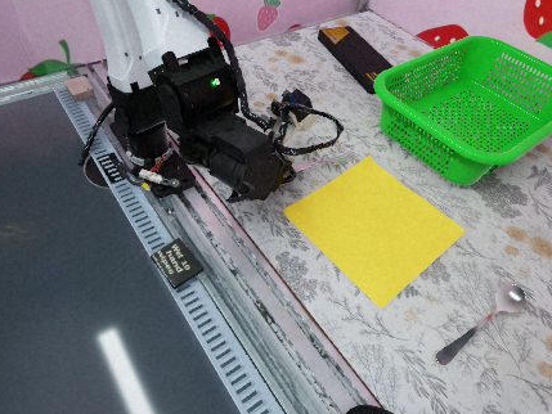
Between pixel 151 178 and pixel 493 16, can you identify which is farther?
pixel 493 16

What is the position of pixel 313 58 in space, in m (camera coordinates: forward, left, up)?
(0.901, -0.085, 0.347)

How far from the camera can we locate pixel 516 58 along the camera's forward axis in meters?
0.795

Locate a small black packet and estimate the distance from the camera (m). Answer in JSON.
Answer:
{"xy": [171, 265], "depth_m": 0.510}

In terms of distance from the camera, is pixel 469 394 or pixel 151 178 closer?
pixel 469 394

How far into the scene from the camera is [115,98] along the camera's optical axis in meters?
0.542

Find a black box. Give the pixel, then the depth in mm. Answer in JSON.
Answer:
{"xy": [367, 64], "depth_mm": 858}

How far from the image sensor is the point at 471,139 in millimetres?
757

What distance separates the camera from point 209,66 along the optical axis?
41.6 centimetres

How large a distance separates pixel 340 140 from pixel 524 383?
45.1 centimetres

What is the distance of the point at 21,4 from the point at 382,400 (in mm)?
832

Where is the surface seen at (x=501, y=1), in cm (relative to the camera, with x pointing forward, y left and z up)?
(85.4, -49.4, 45.4)

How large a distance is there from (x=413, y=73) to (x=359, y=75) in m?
0.128

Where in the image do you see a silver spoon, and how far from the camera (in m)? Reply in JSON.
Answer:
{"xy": [515, 295], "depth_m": 0.536}

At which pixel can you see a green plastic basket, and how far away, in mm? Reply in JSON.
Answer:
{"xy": [460, 160], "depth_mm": 616}

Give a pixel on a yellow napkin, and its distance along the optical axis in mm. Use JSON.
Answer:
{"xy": [355, 226], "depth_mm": 595}

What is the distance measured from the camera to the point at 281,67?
86.5 centimetres

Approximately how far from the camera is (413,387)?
0.456 m

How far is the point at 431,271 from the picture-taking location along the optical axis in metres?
0.558

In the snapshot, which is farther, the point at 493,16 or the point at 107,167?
the point at 493,16

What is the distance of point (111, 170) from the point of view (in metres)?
0.622

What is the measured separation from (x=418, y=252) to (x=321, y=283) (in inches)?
6.19
